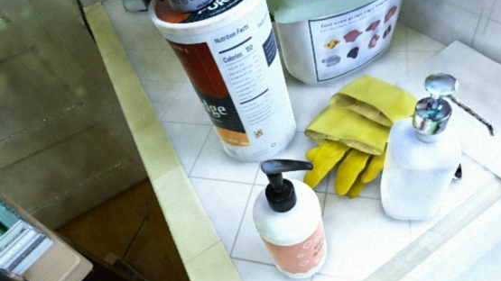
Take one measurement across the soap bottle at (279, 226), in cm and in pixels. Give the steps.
Actual size ≈ 6.3 cm
Opposite edges: (257, 230), (322, 220)
Size in pixels = √((322 − 257)² + (230 − 220)²) = 66 px
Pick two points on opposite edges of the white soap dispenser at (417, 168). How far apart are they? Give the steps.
Actual size ≈ 7.1 cm
Opposite edges: (384, 163), (453, 175)
Size in pixels = √((453 − 384)² + (175 − 163)²) = 70 px
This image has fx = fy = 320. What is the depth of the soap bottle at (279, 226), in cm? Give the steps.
Distance = focal length × actual size ÷ size in pixels = 320 × 6.3 ÷ 66 = 30.5 cm
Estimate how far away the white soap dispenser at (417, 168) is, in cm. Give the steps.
Distance = focal length × actual size ÷ size in pixels = 320 × 7.1 ÷ 70 = 32.5 cm
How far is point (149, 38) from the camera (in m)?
0.793
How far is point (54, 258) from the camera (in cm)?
42.7
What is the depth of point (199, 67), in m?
0.358
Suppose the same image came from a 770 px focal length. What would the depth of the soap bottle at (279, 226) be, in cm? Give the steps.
Distance = focal length × actual size ÷ size in pixels = 770 × 6.3 ÷ 66 = 73.5 cm
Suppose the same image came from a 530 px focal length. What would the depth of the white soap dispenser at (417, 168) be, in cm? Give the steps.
Distance = focal length × actual size ÷ size in pixels = 530 × 7.1 ÷ 70 = 53.8 cm
